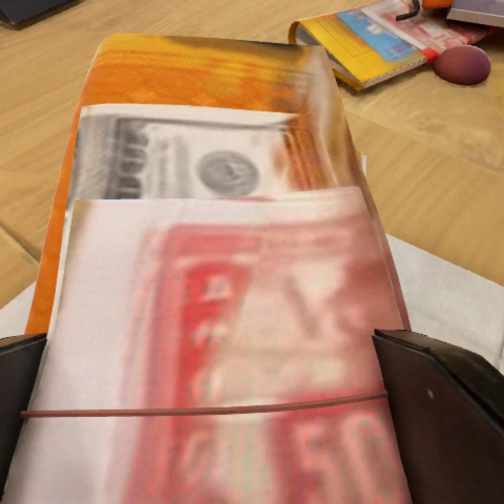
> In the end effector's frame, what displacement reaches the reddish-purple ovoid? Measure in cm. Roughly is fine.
right 17, then up 10, then forward 19
